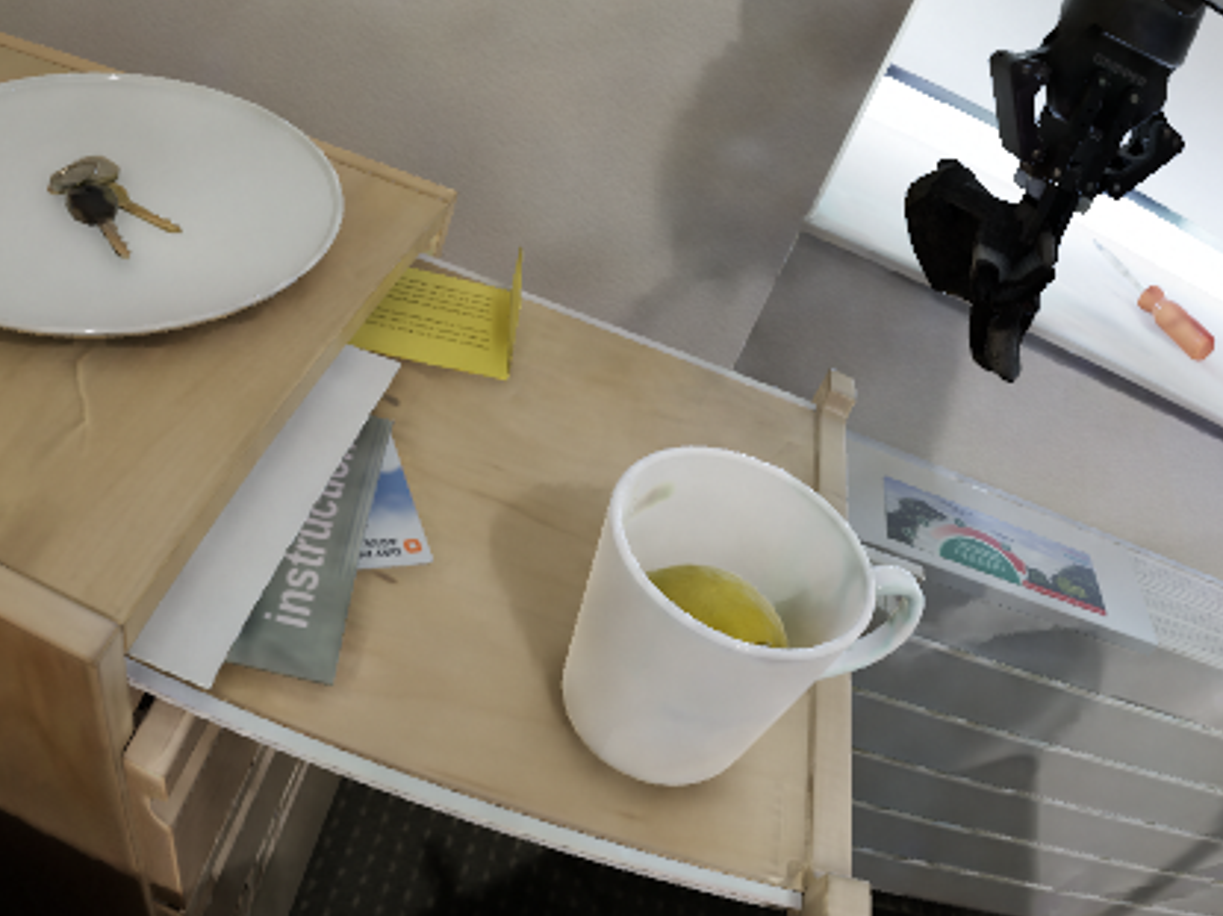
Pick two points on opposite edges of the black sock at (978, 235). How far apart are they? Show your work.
True size ≈ 11.4 cm
Endpoints: (937, 163), (1030, 326)
Apparent size = √((1030 - 937)² + (326 - 163)²) = 188 px
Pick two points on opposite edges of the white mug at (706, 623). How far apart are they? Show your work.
True size ≈ 12.7 cm
Endpoints: (595, 753), (818, 494)
Apparent size = √((818 - 595)² + (753 - 494)²) = 342 px
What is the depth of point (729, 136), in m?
0.646
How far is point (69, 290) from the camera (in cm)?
35.9
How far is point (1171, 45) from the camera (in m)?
0.443
